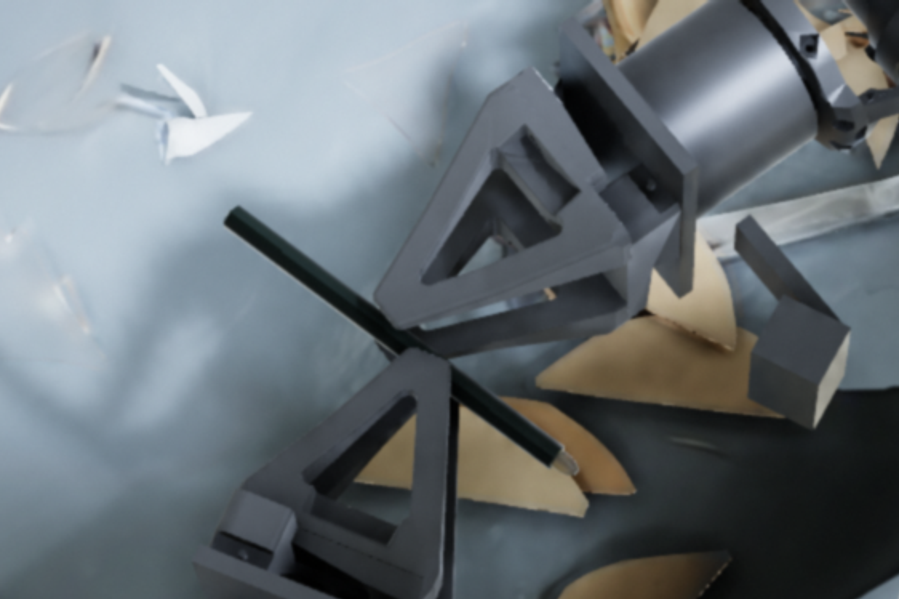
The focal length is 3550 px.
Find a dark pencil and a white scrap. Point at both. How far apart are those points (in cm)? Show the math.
Dark pencil: at (295, 263), depth: about 113.6 cm
White scrap: at (181, 141), depth: about 132.2 cm
Offset in the image plane: about 7.7 cm
Depth offset = 132.2 - 113.6 = 18.6 cm
Distance = sqrt(offset in the image plane^2 + depth offset^2) = sqrt(7.7^2 + 18.6^2) = 20.1 cm
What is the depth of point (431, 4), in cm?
134.7
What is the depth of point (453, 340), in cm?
115.9
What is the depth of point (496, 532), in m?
1.274
